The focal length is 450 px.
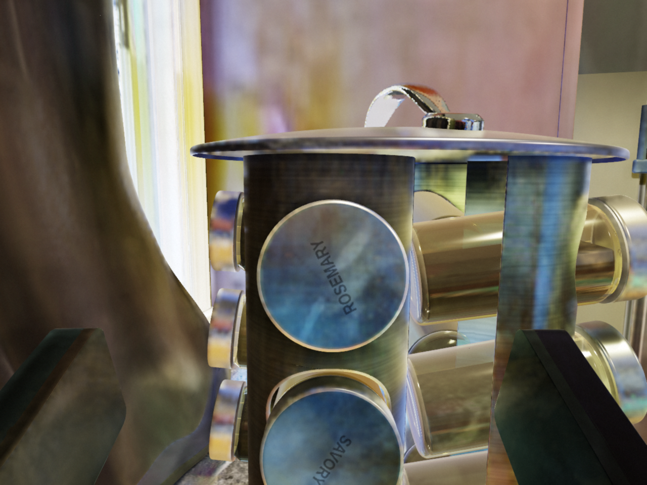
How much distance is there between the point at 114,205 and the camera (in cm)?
55.1

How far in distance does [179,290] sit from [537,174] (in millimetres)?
556

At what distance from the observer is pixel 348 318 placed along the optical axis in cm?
12.9

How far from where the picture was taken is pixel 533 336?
6.8 cm

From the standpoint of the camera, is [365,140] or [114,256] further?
[114,256]

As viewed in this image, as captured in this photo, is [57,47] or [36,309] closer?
[36,309]

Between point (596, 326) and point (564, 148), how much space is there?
0.103 m

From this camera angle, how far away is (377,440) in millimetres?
137

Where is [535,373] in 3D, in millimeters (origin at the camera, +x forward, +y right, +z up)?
(65, 31, -19)

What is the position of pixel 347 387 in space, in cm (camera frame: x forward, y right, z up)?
(13.9, 0.7, -4.5)

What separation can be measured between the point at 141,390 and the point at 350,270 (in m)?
0.472

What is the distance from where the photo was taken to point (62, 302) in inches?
15.86

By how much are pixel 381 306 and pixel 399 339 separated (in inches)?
1.84

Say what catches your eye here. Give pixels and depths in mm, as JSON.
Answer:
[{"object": "spice jar", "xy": [347, 280], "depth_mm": 129}]

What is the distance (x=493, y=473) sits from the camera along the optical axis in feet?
0.558

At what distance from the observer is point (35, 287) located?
0.382 metres

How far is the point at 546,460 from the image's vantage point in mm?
62

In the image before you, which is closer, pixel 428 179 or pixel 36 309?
pixel 428 179
